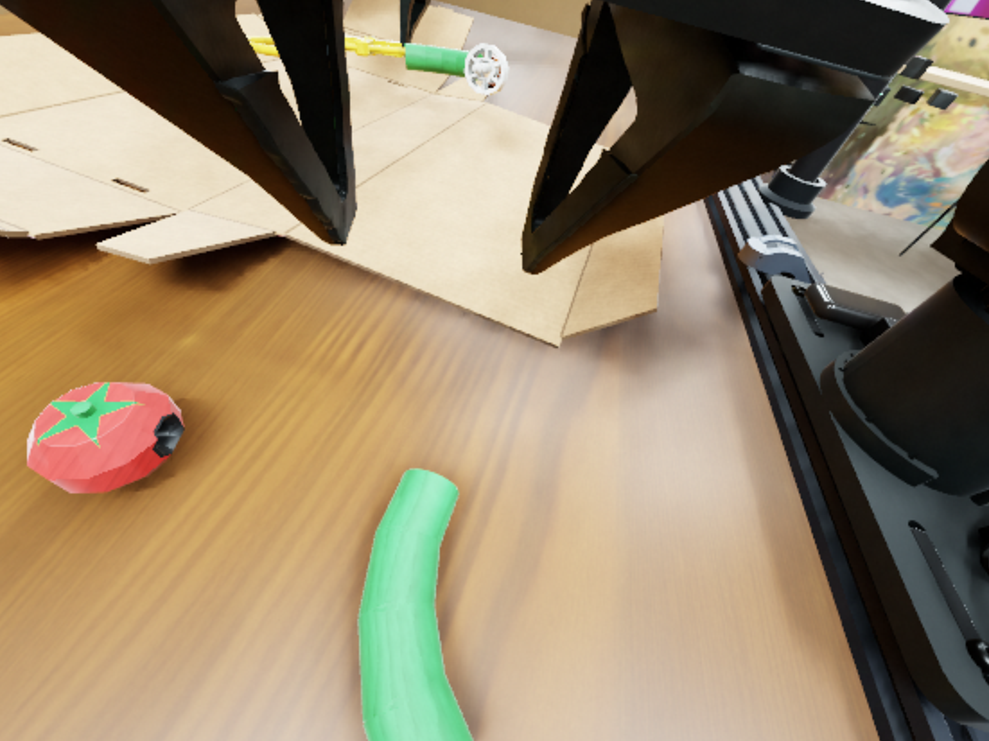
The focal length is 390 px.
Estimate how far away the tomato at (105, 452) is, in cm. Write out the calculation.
Real size ≈ 3.4 cm
Edge pixels: (105, 382), (105, 491)
Apparent size = 491 − 382 = 109 px
Depth = focal length × real size / apparent size = 390 × 3.4 / 109 = 12.2 cm
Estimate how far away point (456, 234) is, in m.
0.256
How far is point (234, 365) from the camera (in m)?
0.169
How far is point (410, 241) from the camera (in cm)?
23.9
